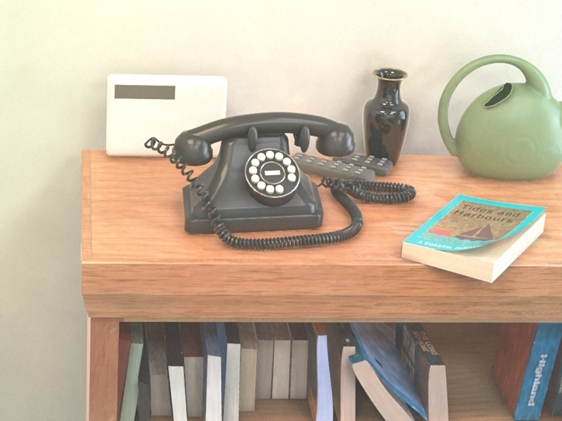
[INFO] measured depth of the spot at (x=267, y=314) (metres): 2.26
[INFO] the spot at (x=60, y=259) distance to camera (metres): 2.67
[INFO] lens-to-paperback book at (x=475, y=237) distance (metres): 2.26
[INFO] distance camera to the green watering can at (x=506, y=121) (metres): 2.48
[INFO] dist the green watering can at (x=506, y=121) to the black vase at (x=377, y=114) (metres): 0.19
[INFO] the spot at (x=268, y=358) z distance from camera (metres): 2.49
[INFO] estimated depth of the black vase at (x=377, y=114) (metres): 2.51
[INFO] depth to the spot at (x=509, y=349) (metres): 2.56
